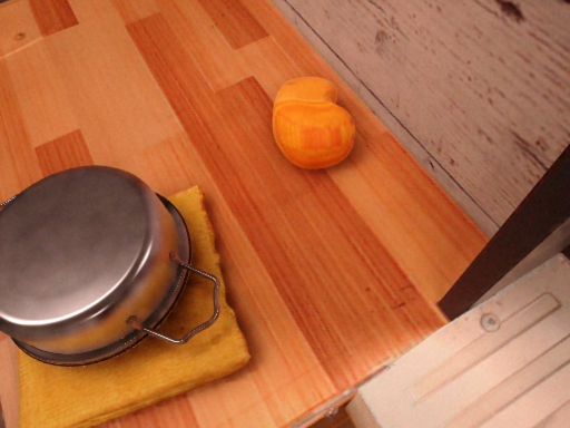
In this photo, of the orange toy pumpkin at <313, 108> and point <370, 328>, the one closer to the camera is point <370, 328>.
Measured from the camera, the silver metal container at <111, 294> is 0.17 metres away.
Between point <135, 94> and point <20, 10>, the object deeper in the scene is point <20, 10>.
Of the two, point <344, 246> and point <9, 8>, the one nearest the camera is point <344, 246>.
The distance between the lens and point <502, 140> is 0.18 metres.
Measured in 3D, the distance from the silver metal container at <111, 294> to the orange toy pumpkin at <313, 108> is 0.14 metres.
